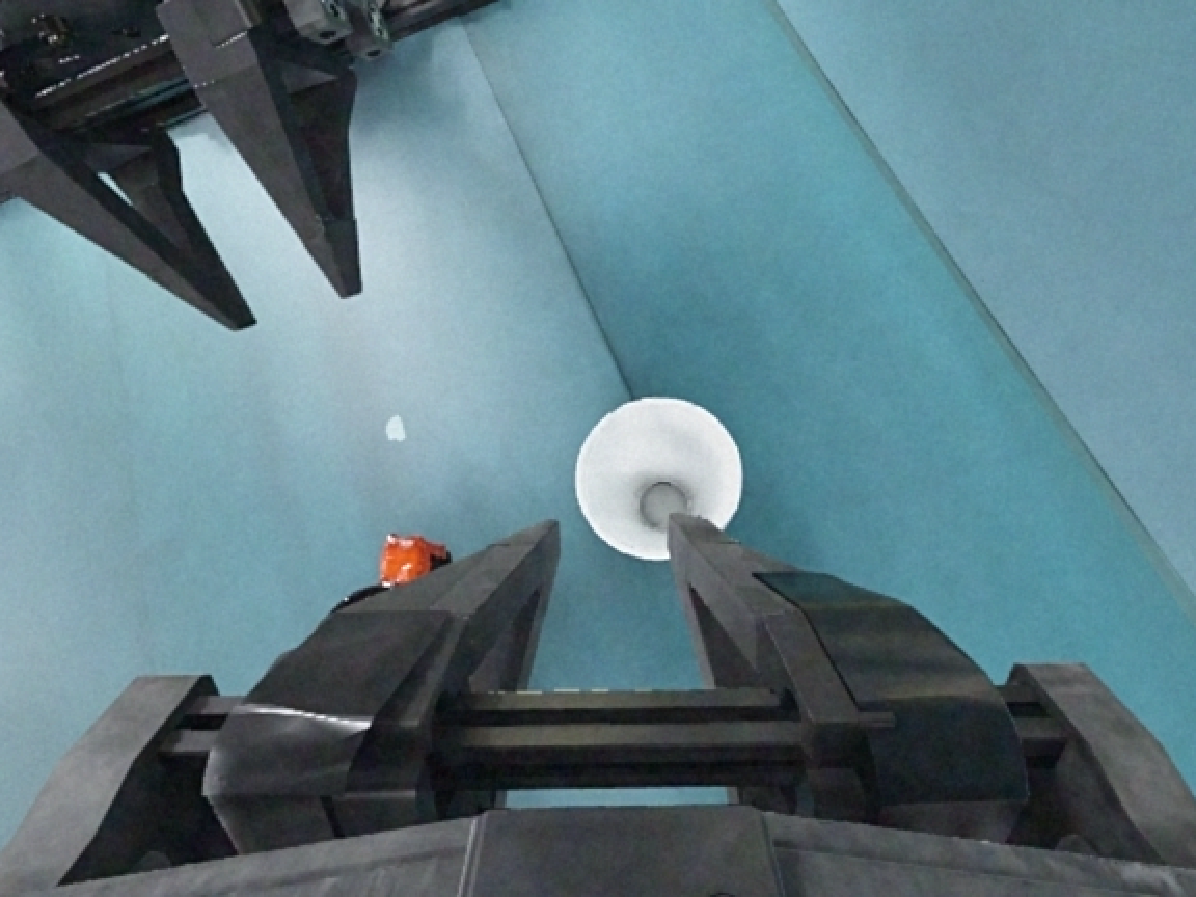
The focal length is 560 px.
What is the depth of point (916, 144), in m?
0.370
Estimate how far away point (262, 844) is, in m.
0.074
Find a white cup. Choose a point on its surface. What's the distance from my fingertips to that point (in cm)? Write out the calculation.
Where the fingertips would meet: pixel (613, 528), depth ~ 16.6 cm
White cup: pixel (659, 424), depth ~ 30.8 cm
Forward = object depth - fingertip depth = 30.8 - 16.6 = 14.2 cm
Right of the fingertips ~ 2.4 cm
Down from the fingertips ~ -3.6 cm
Total distance = sqrt(forward**2 + right**2 + down**2) = sqrt(14.2**2 + 2.4**2 + (-3.6)**2) = 14.8 cm
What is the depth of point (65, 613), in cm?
37.5
